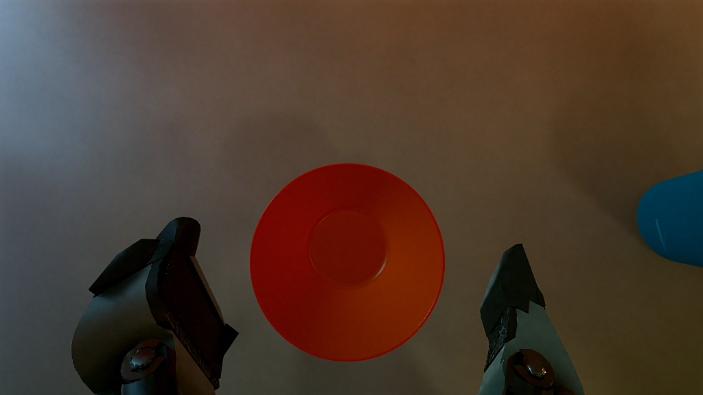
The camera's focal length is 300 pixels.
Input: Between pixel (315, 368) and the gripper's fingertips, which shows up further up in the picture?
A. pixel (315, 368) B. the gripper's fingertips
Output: B
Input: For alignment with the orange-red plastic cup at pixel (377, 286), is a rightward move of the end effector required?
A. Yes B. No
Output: A
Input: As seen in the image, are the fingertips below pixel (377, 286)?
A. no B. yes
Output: A
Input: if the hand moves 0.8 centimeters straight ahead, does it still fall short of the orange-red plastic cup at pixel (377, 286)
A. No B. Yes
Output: B
